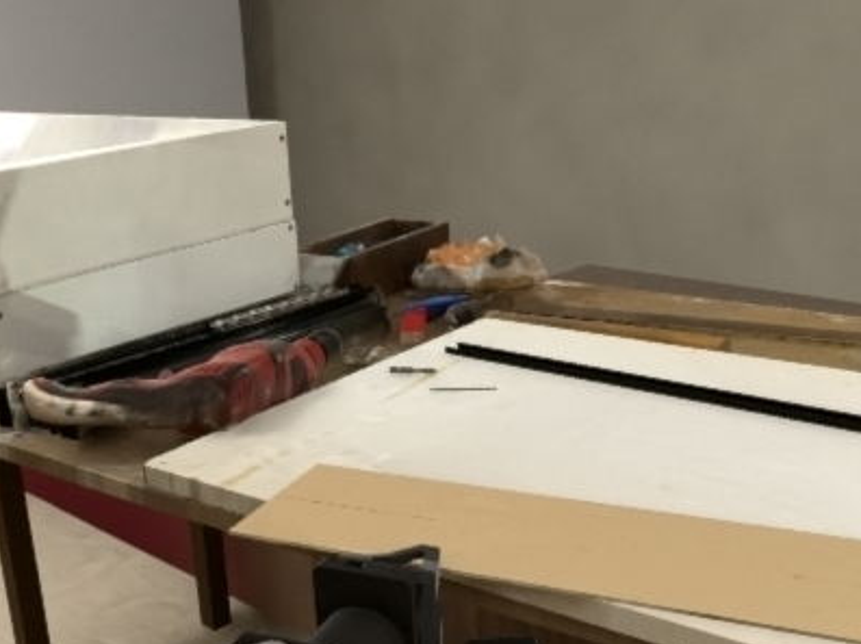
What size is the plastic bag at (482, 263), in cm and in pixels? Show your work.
Actual size ≈ 15.4 cm
Edges: (425, 263), (540, 263)
Apparent size = 540 − 425 = 115 px
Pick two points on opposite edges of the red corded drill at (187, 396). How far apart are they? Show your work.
Actual size ≈ 27.2 cm
Edges: (45, 421), (318, 374)
Apparent size = √((318 − 45)² + (421 − 374)²) = 277 px
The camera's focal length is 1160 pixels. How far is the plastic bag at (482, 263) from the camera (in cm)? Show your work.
Depth = focal length × actual size ÷ apparent size = 1160 × 15.4 ÷ 115 = 155.3 cm
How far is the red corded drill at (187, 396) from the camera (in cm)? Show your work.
Depth = focal length × actual size ÷ apparent size = 1160 × 27.2 ÷ 277 = 113.9 cm
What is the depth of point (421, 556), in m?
0.760
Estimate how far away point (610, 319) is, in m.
1.412
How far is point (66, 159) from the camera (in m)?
1.202
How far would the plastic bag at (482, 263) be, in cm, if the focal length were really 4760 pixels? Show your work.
Depth = focal length × actual size ÷ apparent size = 4760 × 15.4 ÷ 115 = 637.4 cm
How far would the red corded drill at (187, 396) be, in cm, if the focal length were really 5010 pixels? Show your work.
Depth = focal length × actual size ÷ apparent size = 5010 × 27.2 ÷ 277 = 492.0 cm
